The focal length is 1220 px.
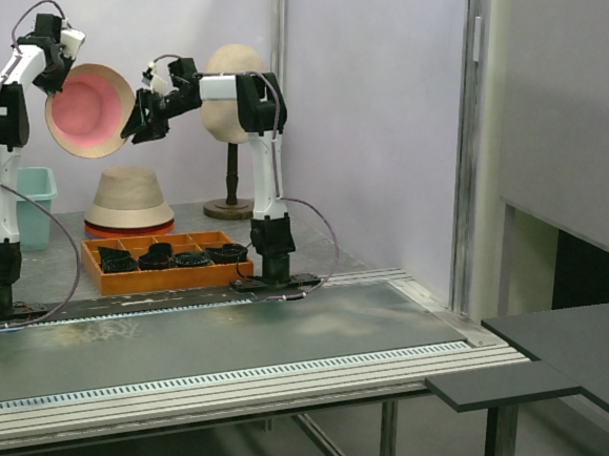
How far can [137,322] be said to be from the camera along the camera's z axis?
2521mm

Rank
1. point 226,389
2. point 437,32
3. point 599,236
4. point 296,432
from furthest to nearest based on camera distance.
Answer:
point 296,432, point 599,236, point 437,32, point 226,389

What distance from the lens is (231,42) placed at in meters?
3.425

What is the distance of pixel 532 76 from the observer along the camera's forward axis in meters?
3.640

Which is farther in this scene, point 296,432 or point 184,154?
point 296,432

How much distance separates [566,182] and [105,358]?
1.692 m

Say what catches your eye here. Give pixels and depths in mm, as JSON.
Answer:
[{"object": "rolled dark green necktie", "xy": [109, 255], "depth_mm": 2747}, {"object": "beige hat", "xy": [128, 207], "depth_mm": 3053}]

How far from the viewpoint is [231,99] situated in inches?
109.08

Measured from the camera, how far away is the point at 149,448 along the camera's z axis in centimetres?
364.8

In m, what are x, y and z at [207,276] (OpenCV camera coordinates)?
(-0.219, 0.111, 2.754)

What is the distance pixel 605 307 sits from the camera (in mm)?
2696

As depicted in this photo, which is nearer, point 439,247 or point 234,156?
point 439,247

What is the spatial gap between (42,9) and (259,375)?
4.552ft

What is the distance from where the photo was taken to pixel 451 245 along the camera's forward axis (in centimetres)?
261.6

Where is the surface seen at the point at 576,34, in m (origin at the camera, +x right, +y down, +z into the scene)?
(0.760, -0.542, 3.417)

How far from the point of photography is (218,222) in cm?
327.2

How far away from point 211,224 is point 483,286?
3.875 feet

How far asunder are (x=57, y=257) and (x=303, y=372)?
2.936 feet
